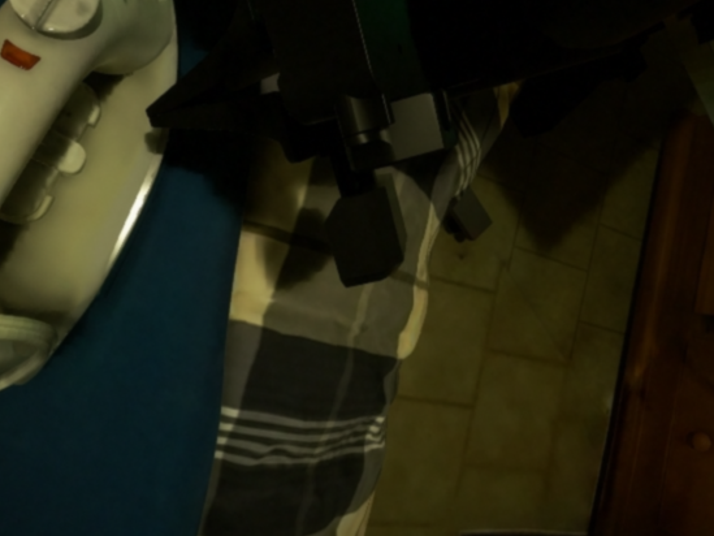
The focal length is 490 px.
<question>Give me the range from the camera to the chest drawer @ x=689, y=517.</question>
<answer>124.8cm</answer>
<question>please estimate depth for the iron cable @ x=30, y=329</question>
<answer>14.9cm</answer>
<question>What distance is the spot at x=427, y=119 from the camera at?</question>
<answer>14.4cm</answer>
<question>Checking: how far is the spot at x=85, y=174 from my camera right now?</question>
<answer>24.6cm</answer>
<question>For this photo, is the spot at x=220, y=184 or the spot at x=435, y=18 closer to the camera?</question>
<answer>the spot at x=435, y=18</answer>
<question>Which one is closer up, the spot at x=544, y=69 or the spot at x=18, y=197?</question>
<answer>the spot at x=544, y=69</answer>
